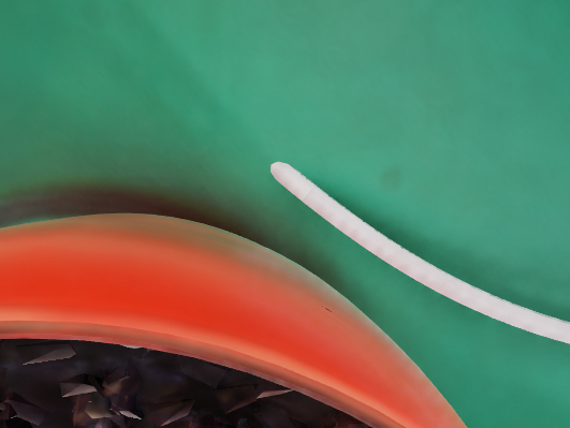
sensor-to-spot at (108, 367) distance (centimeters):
11.1
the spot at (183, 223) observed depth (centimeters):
12.8
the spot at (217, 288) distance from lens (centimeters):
8.6
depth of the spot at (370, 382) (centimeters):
8.2
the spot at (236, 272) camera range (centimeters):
9.7
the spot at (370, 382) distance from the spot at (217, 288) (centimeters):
2.3
